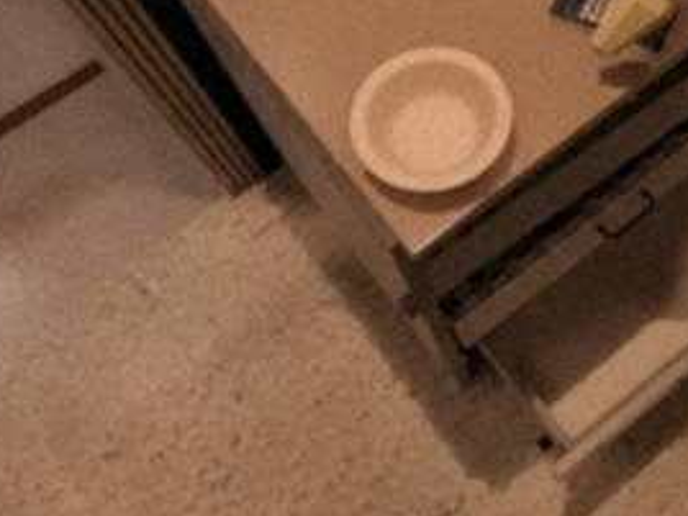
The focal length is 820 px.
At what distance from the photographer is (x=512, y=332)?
1.426m

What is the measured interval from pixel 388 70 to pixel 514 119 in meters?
0.137

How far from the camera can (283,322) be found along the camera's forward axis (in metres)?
1.752

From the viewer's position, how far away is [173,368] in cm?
177.4

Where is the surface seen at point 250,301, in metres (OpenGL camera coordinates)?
(-0.192, -0.088, -1.784)

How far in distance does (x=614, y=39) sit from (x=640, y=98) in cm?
17.5

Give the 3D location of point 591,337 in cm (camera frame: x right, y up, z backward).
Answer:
(42.7, -13.8, -139.1)

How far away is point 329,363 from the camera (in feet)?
5.577

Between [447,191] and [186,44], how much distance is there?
76.3cm

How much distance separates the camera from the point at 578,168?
2.995ft

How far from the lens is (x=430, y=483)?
1578mm

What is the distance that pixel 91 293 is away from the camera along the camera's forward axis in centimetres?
187.5

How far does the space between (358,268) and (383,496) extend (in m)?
0.456

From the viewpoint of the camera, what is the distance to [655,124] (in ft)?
3.100
